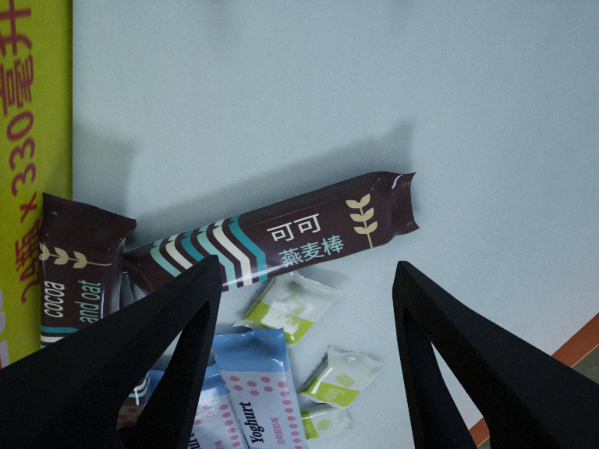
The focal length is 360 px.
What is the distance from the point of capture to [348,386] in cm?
24.2

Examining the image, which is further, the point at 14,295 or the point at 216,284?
the point at 14,295

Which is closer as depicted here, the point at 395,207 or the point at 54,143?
the point at 54,143

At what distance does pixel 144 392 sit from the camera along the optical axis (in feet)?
0.703

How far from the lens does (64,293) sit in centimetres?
15.0

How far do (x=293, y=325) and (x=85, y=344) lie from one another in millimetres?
152

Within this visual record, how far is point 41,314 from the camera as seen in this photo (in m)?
0.157

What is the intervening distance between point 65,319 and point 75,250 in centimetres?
3.8

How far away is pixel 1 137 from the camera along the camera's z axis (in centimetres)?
10.5

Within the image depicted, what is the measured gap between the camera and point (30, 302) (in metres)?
0.151

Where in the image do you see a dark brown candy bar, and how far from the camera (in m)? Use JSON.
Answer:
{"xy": [242, 249], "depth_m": 0.164}

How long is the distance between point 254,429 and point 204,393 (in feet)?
0.176

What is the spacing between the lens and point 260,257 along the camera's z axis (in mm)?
167

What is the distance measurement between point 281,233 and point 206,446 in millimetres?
199

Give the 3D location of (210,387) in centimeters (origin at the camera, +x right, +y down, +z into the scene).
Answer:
(-5.7, 10.5, 23.3)

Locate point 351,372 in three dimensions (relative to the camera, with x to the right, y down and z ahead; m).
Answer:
(0.033, 0.096, 0.234)

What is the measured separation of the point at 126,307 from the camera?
7.7 centimetres

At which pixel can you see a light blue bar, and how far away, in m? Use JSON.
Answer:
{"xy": [278, 417], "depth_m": 0.247}

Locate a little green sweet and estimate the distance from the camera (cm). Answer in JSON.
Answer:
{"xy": [334, 379], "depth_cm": 23.7}

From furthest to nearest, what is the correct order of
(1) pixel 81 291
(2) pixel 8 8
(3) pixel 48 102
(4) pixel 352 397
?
(4) pixel 352 397 → (1) pixel 81 291 → (3) pixel 48 102 → (2) pixel 8 8
